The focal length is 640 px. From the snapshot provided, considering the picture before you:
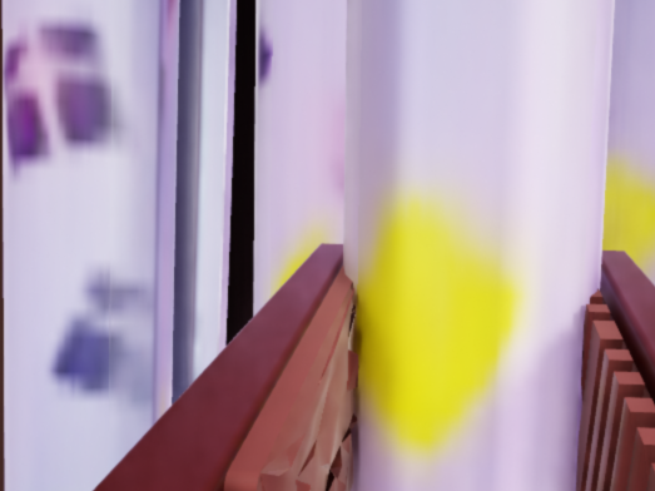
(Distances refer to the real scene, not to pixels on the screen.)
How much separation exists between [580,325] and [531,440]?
0.041ft

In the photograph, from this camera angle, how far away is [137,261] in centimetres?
12.1

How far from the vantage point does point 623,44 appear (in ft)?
0.341

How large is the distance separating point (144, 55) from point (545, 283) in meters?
0.089

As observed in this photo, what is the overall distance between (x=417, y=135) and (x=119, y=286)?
0.244 feet

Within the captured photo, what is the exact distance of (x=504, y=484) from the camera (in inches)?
2.24

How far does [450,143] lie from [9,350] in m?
0.095

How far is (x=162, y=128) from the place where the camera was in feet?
0.412

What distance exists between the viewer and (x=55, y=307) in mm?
117

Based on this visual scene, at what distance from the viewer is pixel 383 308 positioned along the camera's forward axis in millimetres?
63

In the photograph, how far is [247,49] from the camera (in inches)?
5.72

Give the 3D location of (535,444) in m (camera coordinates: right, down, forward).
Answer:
(0.020, 0.019, 0.057)

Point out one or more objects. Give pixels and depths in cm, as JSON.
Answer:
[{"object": "floral lilac roll", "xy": [461, 63], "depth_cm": 5.9}]

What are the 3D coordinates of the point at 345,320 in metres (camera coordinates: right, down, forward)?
(0.002, 0.007, 0.061)

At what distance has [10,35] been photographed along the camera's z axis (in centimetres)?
12.4
